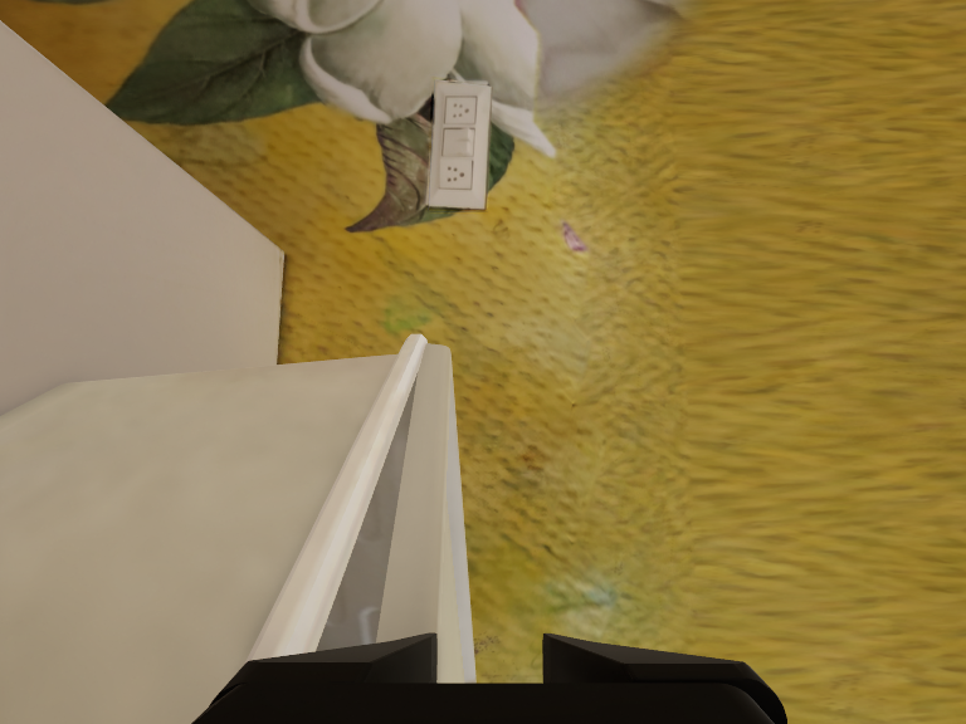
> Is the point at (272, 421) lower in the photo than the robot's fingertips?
no
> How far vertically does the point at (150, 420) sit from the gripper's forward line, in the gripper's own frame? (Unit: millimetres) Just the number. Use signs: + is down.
-56
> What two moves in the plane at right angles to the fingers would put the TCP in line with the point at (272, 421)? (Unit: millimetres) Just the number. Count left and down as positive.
[123, -56]
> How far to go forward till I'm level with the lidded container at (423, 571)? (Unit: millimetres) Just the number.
74
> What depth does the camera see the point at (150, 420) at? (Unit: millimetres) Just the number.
309
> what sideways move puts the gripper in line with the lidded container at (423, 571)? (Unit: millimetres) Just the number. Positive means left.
27
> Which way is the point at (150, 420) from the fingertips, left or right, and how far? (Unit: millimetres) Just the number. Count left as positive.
204
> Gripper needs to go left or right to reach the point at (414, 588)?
left
